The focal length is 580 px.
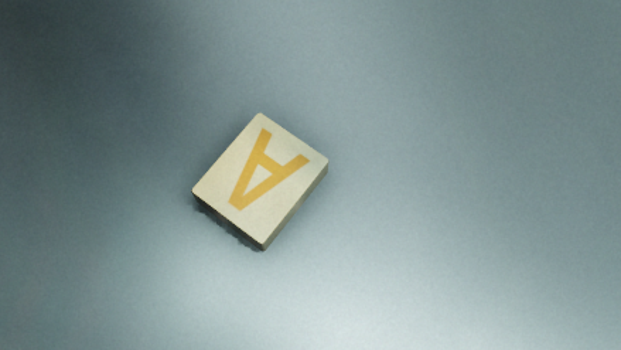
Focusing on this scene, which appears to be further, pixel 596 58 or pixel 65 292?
pixel 596 58

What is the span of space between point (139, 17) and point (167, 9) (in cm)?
1.1

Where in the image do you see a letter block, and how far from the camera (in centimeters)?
[282,169], 18.1 centimeters

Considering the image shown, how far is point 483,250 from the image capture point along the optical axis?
185 mm

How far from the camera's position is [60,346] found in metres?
0.17

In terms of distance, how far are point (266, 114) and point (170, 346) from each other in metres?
0.08

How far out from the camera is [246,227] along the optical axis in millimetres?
174

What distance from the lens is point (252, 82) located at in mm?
204

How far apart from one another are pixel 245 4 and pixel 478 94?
0.294 feet

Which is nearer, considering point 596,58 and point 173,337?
point 173,337

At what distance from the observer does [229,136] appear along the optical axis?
7.75 inches

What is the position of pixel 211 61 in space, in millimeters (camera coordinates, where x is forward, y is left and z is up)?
(207, 36, 40)

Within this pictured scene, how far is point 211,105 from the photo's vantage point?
20.1 centimetres

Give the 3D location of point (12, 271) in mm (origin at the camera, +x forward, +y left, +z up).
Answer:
(179, 95, -30)

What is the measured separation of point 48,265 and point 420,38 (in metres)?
0.15

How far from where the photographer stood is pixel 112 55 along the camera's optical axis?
0.680 feet

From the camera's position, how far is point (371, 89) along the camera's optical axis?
204 mm

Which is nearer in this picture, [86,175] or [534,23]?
[86,175]
